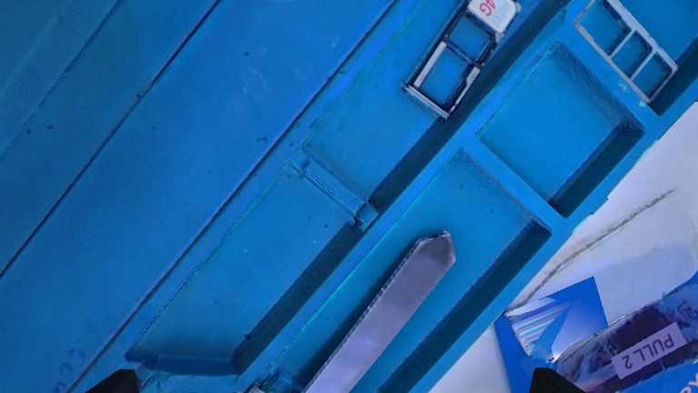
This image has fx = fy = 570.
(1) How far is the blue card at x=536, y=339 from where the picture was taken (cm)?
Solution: 19.4 cm or so.
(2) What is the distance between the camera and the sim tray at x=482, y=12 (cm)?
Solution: Close to 16.0 cm.
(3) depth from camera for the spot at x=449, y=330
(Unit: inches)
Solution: 7.2 in, roughly.
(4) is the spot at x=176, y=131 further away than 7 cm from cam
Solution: Yes.
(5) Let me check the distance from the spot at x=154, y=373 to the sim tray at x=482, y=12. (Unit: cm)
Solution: Roughly 14.0 cm.
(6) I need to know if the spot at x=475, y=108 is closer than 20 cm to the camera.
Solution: Yes.
